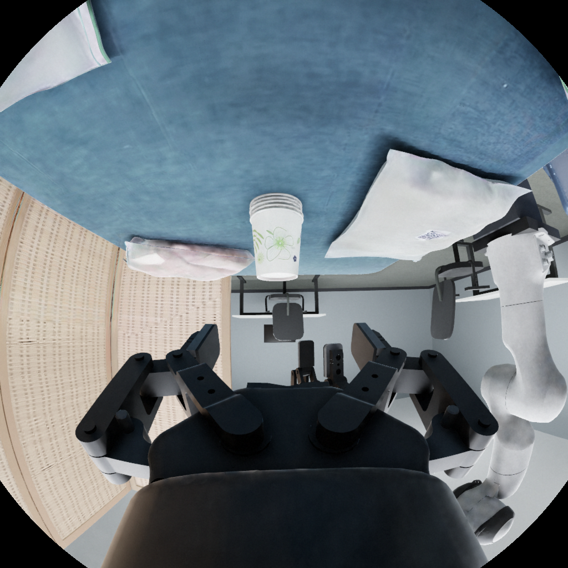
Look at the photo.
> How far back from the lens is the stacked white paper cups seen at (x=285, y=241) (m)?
The camera is separated from the stacked white paper cups seen at (x=285, y=241) by 0.282 metres.
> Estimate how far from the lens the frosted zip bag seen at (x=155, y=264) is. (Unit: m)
The scene depth at the frosted zip bag seen at (x=155, y=264) is 0.427 metres.
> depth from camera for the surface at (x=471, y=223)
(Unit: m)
The camera is separated from the surface at (x=471, y=223) by 0.220 metres.
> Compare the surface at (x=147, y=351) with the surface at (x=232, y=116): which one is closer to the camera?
Comparing how far the surface at (x=147, y=351) and the surface at (x=232, y=116) are from the camera, the nearer is the surface at (x=232, y=116).
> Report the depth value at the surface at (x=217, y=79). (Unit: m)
As far as I can tell, the surface at (x=217, y=79) is 0.119 metres from the camera.
